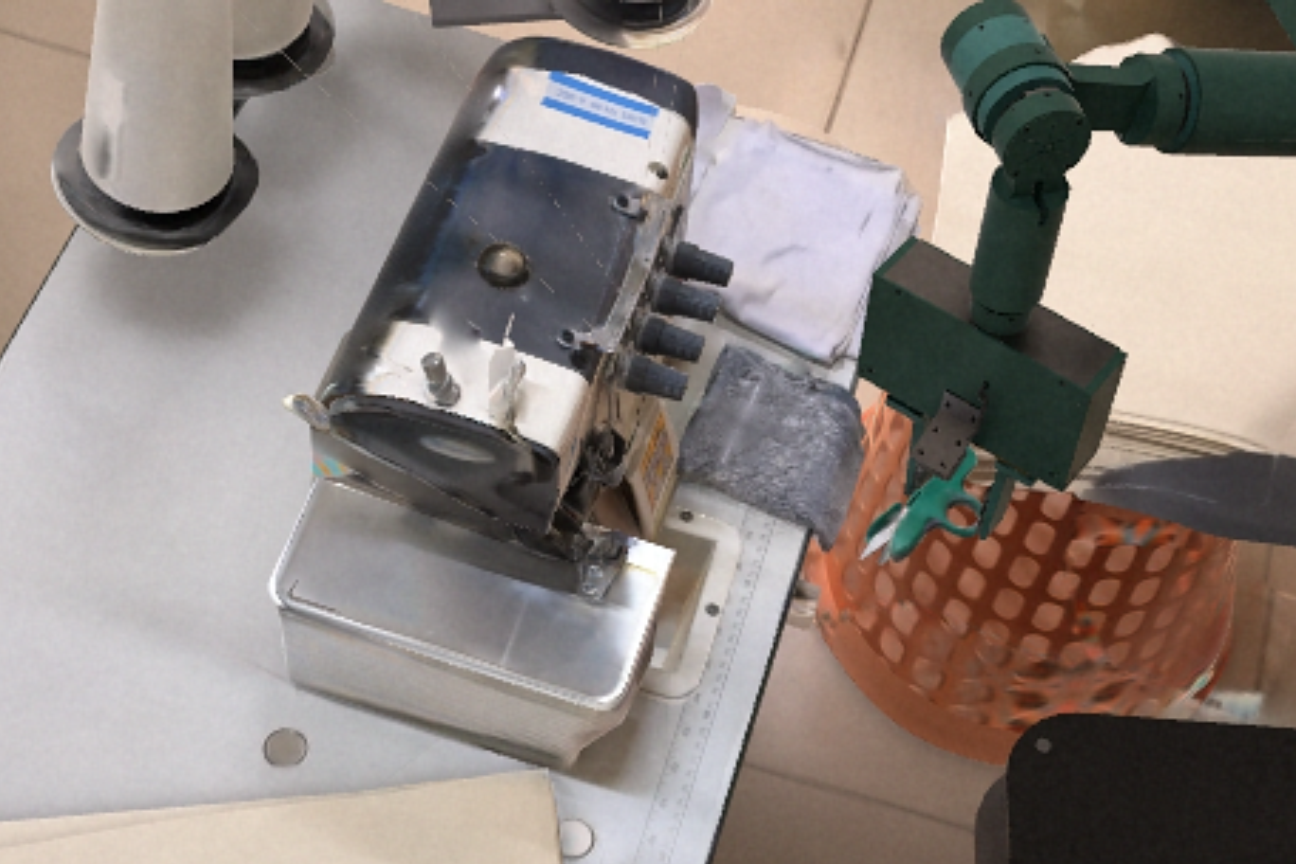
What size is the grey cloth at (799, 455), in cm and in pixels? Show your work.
Actual size ≈ 12.1 cm
Edges: (696, 408), (857, 481)
Size in pixels = √((857 - 696)² + (481 - 408)²) = 177 px
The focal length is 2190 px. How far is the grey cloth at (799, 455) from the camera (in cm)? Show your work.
Distance = focal length × actual size / size in pixels = 2190 × 12.1 / 177 = 149.7 cm
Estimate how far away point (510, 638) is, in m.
1.27
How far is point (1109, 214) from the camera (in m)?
1.86
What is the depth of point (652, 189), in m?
1.29
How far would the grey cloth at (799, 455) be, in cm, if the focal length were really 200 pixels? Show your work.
Distance = focal length × actual size / size in pixels = 200 × 12.1 / 177 = 13.7 cm
